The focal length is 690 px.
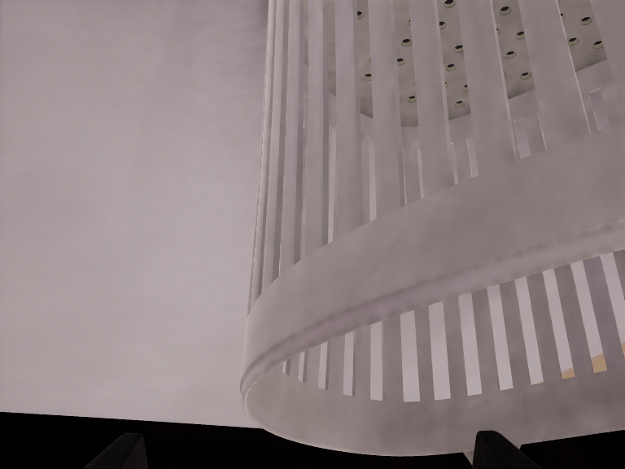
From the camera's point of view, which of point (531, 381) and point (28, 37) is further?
point (531, 381)

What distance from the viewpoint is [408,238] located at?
77 millimetres

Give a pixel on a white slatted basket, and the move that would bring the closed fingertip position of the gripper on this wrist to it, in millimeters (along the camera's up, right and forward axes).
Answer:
[510, 191], offset (40, 21, -36)

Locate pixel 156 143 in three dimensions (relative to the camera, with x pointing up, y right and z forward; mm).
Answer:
(27, -47, 208)

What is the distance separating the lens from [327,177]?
3.74 inches

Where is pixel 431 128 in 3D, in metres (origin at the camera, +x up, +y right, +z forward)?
(0.013, 0.014, 0.081)

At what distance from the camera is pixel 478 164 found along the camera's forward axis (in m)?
0.075

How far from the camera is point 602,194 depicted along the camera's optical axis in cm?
6.4

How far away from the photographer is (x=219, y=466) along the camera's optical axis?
1.213 m

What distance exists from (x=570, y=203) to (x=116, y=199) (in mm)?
194

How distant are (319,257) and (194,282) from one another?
0.214m

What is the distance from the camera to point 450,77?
17.9 centimetres

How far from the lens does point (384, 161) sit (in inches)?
3.34

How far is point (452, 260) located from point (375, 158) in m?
0.020

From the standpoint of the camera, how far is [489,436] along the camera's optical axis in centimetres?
10.0

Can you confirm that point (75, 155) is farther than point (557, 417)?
Yes

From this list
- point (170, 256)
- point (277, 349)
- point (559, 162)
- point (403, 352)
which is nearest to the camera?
point (559, 162)

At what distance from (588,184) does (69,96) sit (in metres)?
0.158
